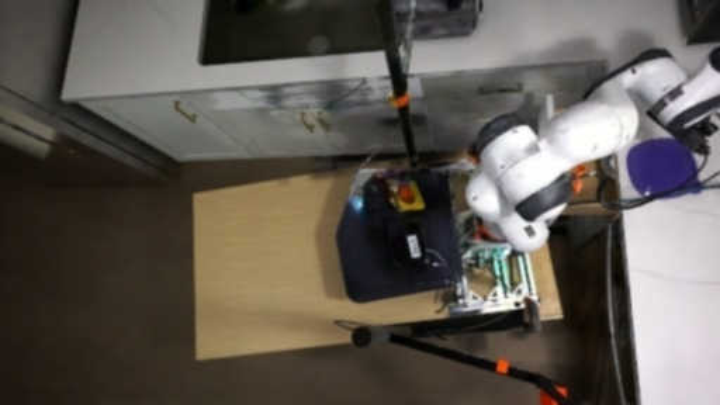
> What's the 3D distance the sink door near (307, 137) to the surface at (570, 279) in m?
1.36 meters.
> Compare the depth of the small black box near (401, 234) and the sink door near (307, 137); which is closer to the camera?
The small black box.
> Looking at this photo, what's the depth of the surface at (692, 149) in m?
1.10 meters.
